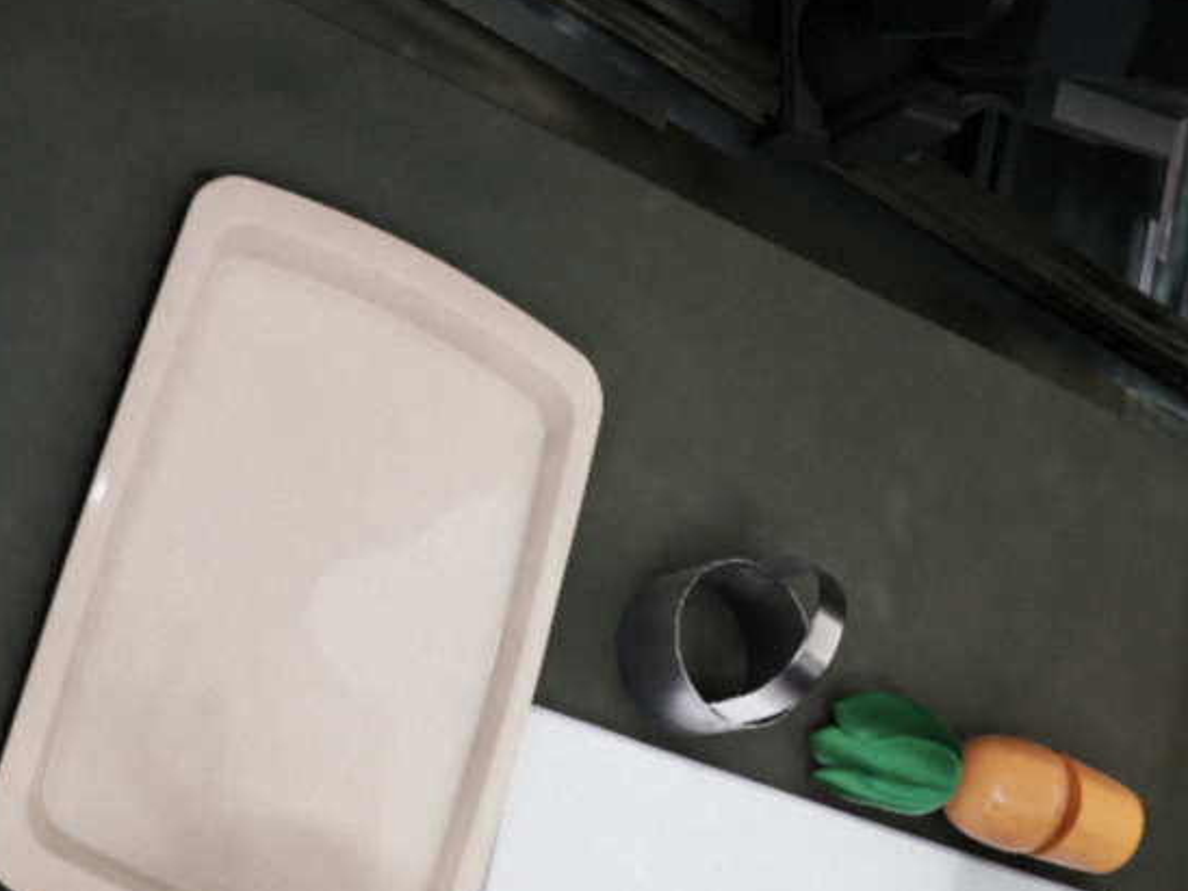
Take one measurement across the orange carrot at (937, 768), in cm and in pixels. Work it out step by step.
Real size ≈ 9.5 cm
Edge pixels: (817, 730), (1064, 809)
Size in pixels = sqrt((1064 - 817)^2 + (809 - 730)^2) = 259 px
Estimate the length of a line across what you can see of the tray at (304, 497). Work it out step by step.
Real size ≈ 14.8 cm
Edge pixels: (77, 526), (537, 677)
Size in pixels = sqrt((537 - 77)^2 + (677 - 526)^2) = 484 px
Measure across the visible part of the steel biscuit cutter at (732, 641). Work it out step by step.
Real size ≈ 5.6 cm
Edge pixels: (720, 561), (745, 728)
Size in pixels = sqrt((745 - 720)^2 + (728 - 561)^2) = 169 px
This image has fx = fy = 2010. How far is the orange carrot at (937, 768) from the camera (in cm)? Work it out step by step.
Depth = focal length * real size / size in pixels = 2010 * 9.5 / 259 = 73.7 cm
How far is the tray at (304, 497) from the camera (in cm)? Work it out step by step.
Depth = focal length * real size / size in pixels = 2010 * 14.8 / 484 = 61.5 cm
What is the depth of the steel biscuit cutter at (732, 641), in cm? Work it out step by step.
Depth = focal length * real size / size in pixels = 2010 * 5.6 / 169 = 66.6 cm
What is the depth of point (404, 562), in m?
0.612
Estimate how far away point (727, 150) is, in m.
0.720
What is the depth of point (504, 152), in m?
0.660
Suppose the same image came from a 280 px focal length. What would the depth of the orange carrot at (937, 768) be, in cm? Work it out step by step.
Depth = focal length * real size / size in pixels = 280 * 9.5 / 259 = 10.3 cm
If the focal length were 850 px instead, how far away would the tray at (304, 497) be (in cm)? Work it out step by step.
Depth = focal length * real size / size in pixels = 850 * 14.8 / 484 = 26.0 cm
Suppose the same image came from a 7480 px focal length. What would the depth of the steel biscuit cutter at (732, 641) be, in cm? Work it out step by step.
Depth = focal length * real size / size in pixels = 7480 * 5.6 / 169 = 247.9 cm
